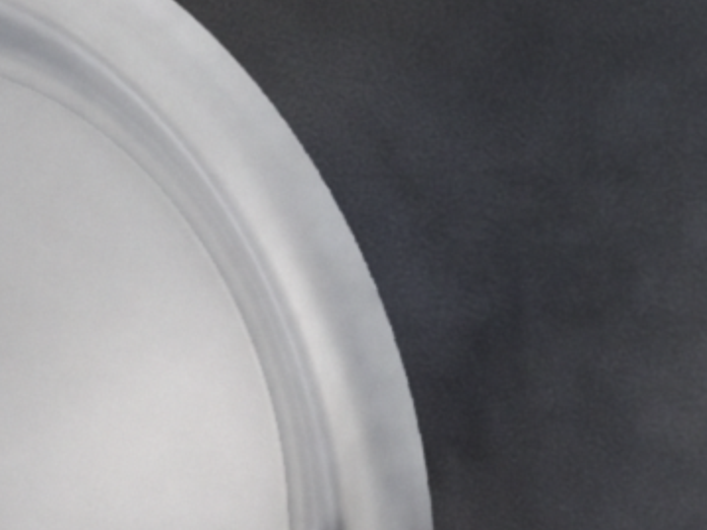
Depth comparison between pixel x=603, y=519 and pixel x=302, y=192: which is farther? Probably pixel x=603, y=519.
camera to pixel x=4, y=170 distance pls I'd say 14.9 cm.
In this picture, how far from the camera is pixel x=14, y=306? That's 15.2 cm.
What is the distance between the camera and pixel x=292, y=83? Maybe 18.4 cm.
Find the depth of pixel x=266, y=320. Roughly 13.0 cm from the viewpoint.
